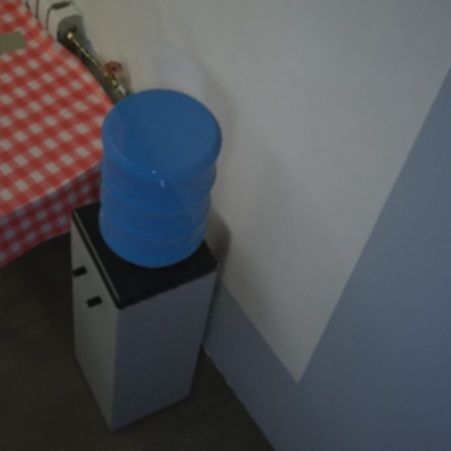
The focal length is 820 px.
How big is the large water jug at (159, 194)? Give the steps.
Real span ~ 44.1 cm
Edges: (157, 267), (163, 89)
Apparent span = sqrt((163 - 157)**2 + (267 - 89)**2) = 178 px
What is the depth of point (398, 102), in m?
1.519
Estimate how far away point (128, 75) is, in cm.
252.1
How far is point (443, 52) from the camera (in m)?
1.374
